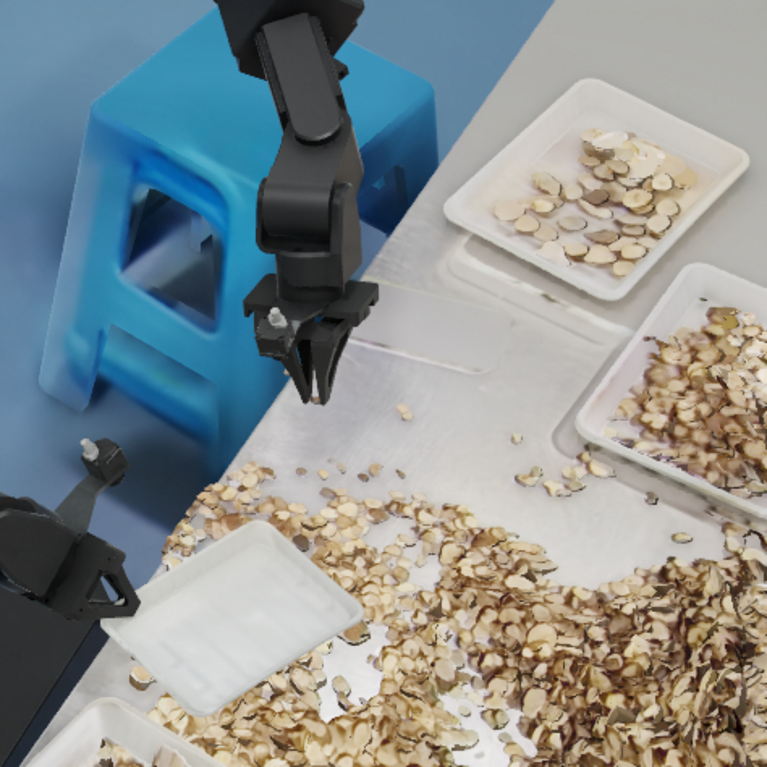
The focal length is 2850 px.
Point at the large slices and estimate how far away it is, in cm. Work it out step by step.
Pixel: (623, 159)
Opposite edges: (582, 173), (694, 173)
Size in pixels = 694 − 582 = 112 px
Actual size ≈ 11.2 cm
Distance from the camera = focal length × actual size ÷ size in pixels = 2850 × 11.2 ÷ 112 = 285.0 cm
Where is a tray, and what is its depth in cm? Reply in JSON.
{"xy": [560, 152], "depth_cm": 285.2}
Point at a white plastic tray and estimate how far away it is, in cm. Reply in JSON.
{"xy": [225, 625], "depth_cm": 231.7}
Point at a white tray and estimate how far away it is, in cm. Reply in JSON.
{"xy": [740, 290], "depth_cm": 270.7}
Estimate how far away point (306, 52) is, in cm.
240.4
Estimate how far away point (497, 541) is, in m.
2.494
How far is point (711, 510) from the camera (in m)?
2.540
